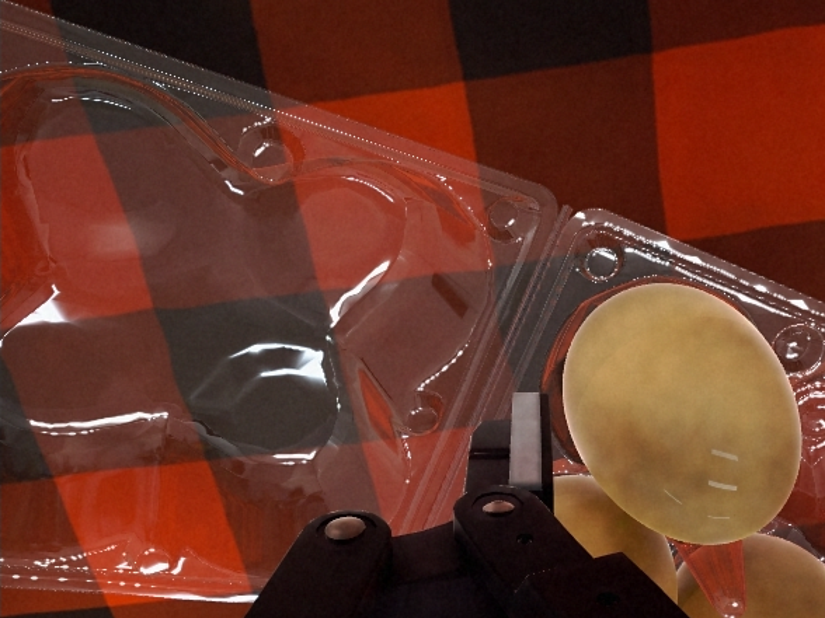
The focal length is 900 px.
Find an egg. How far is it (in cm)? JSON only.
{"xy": [641, 390], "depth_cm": 16.2}
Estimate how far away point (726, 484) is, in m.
0.155
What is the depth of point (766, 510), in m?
0.159
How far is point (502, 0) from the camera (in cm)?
18.2
